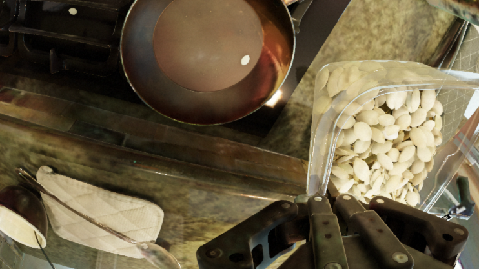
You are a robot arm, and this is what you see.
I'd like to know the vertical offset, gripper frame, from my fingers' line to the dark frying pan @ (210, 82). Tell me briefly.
Around 8.2 centimetres up, I think.
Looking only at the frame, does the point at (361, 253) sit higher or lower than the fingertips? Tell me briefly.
In the frame, the point at (361, 253) appears lower than the fingertips.
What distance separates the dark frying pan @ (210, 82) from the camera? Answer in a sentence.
The dark frying pan @ (210, 82) sits about 29.4 centimetres away.
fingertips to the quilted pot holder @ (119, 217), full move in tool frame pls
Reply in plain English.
25.2 centimetres to the left, 9.2 centimetres down and 8.3 centimetres forward from the fingertips.
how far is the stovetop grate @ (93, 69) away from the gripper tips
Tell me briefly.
35.4 centimetres.
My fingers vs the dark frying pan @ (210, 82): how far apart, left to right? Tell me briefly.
Maybe 11.7 centimetres to the left.
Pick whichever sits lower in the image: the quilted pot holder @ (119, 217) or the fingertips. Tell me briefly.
The quilted pot holder @ (119, 217) is lower in the image.
